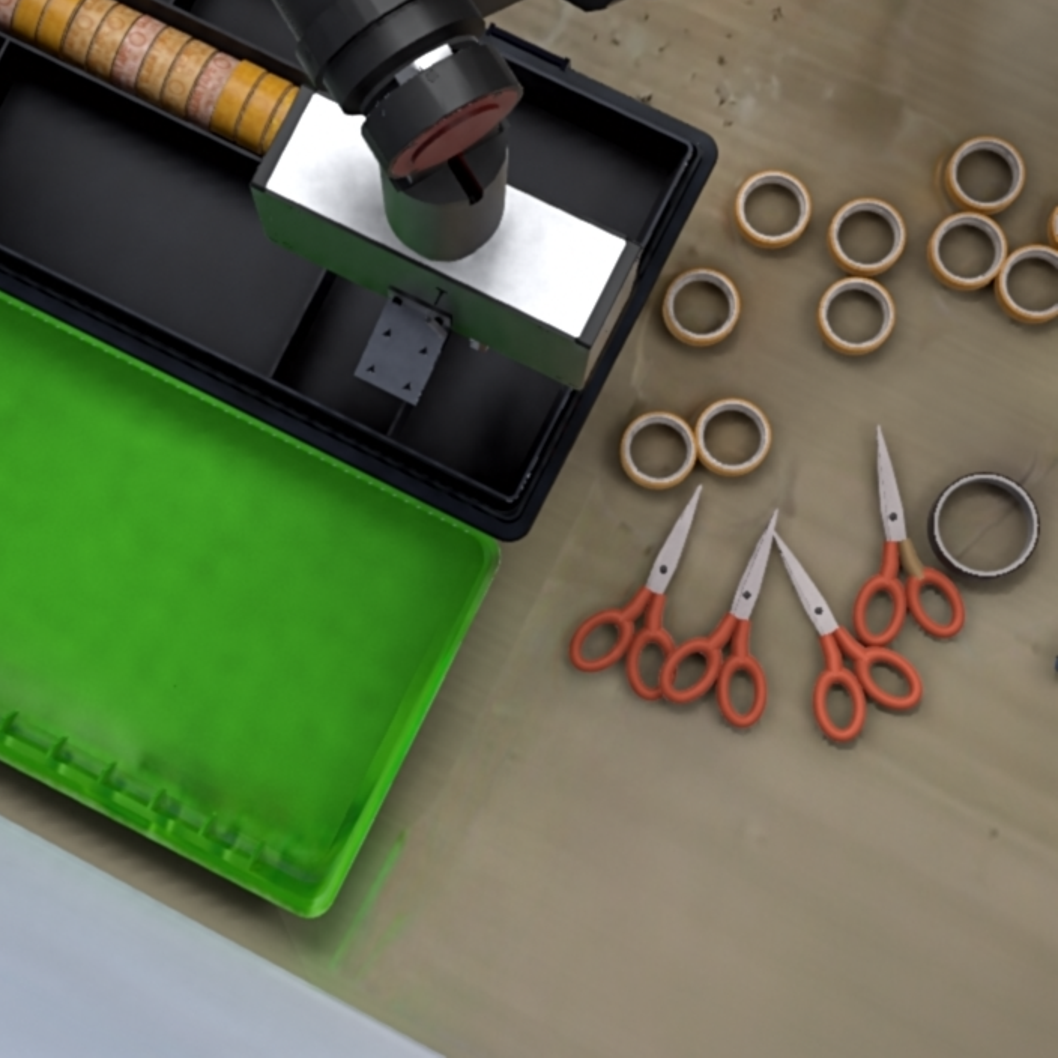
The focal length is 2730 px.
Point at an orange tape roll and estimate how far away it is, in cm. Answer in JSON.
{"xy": [863, 283], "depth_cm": 126.1}
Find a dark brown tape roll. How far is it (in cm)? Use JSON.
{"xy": [1027, 505], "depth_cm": 124.5}
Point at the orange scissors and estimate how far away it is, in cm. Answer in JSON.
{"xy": [714, 658], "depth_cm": 124.5}
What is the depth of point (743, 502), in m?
1.264
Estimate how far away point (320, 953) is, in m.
1.251
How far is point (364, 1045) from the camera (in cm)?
109.7
